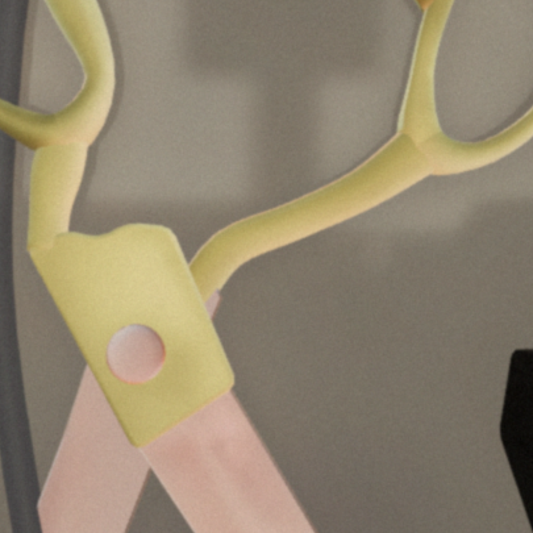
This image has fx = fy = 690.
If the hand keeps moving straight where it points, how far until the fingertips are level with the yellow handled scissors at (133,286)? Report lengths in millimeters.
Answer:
36 mm
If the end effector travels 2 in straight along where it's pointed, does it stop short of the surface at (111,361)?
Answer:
no
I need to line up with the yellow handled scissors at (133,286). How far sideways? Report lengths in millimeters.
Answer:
left 16 mm
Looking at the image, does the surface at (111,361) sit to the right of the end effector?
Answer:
no
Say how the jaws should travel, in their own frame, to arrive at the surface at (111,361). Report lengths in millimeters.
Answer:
left 20 mm / down 12 mm / forward 28 mm
